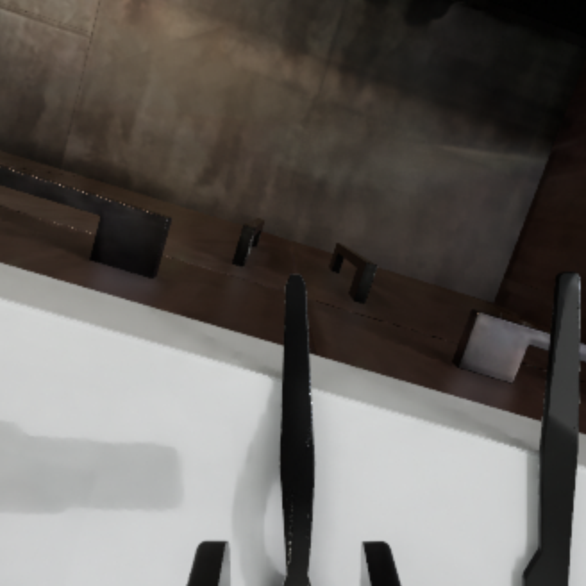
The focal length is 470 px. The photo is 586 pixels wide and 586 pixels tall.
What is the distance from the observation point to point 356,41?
0.924m

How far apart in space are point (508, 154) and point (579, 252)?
1.120 feet

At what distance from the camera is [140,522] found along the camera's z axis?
14.9cm

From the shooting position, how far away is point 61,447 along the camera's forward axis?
0.471 feet

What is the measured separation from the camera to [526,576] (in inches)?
5.99

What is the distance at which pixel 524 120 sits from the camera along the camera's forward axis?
959mm

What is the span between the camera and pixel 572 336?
0.452ft

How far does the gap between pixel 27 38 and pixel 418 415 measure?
42.94 inches

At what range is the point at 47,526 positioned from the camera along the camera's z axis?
0.486 ft

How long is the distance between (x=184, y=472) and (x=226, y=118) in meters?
0.906

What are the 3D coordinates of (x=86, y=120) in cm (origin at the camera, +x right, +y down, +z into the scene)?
(-41.8, -35.3, 94.1)

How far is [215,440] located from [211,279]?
0.164m

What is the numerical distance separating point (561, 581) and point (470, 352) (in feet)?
0.422

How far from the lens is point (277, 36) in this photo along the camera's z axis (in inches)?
36.18

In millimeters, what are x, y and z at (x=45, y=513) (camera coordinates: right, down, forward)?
(-76, 67, 147)

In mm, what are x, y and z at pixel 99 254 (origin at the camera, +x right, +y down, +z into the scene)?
(-102, -21, 247)

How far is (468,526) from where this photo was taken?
15.1cm
